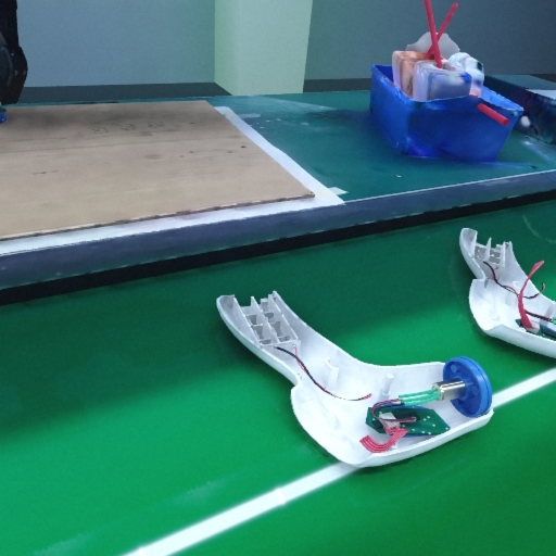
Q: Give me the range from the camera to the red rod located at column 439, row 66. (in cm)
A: 52.3
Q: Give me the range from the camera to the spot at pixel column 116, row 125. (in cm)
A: 52.2
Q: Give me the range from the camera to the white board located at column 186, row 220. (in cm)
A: 36.8
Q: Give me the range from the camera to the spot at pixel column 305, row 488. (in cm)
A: 20.9
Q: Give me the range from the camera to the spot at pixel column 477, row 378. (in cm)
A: 22.8
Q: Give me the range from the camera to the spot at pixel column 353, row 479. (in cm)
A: 21.4
